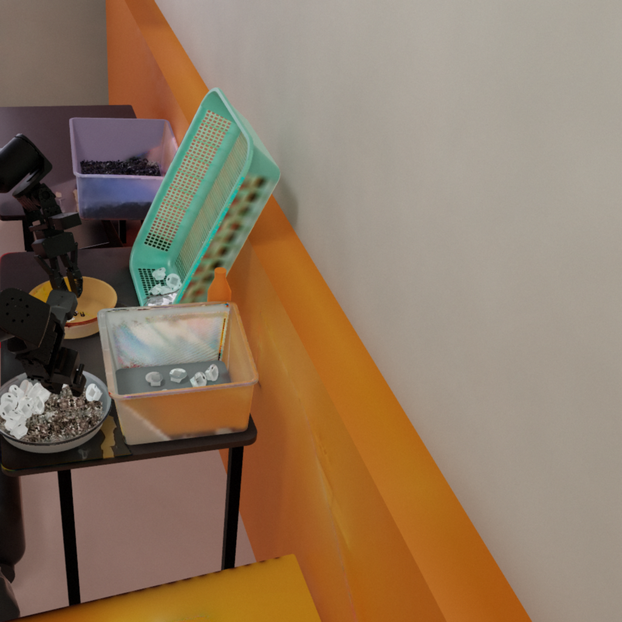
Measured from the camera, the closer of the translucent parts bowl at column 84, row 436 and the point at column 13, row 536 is the translucent parts bowl at column 84, row 436.
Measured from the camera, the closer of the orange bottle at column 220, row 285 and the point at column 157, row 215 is the orange bottle at column 220, row 285.
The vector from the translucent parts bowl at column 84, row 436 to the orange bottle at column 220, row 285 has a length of 0.4 metres.
